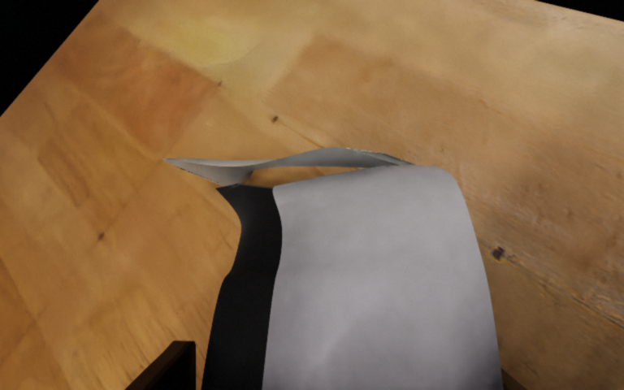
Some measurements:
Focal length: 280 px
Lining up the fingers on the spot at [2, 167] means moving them 12.2 inches left and 3.4 inches up.
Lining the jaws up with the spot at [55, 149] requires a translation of 9.6 inches left and 4.1 inches up.
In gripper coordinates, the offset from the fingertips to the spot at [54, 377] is 7.1 inches left, 2.6 inches down and 3.3 inches forward.
